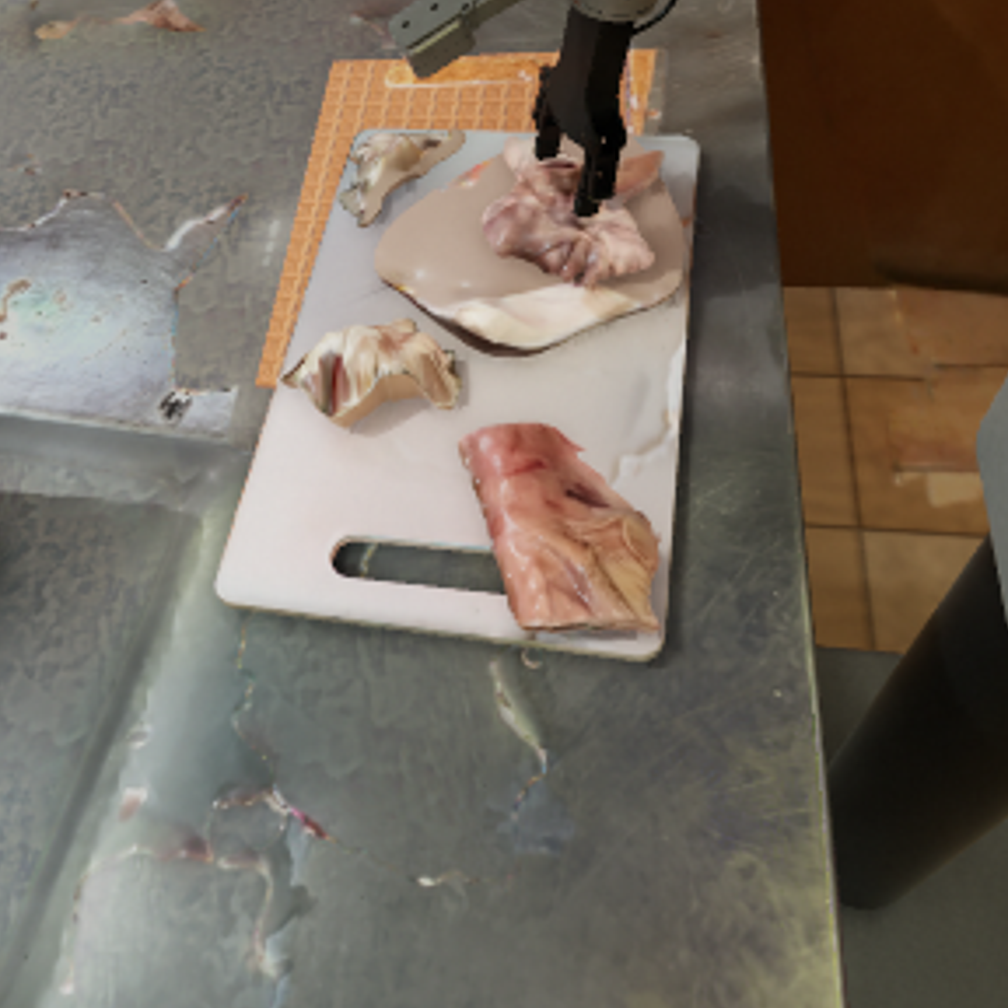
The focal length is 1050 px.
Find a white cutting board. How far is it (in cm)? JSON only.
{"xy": [278, 537], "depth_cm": 70.0}
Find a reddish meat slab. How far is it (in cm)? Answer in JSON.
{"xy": [540, 509], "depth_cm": 65.9}
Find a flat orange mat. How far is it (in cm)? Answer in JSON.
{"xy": [351, 103], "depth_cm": 96.3}
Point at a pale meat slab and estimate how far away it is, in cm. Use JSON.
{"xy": [428, 267], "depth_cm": 79.7}
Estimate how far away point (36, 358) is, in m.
0.84
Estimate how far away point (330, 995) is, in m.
0.55
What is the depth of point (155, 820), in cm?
61.4
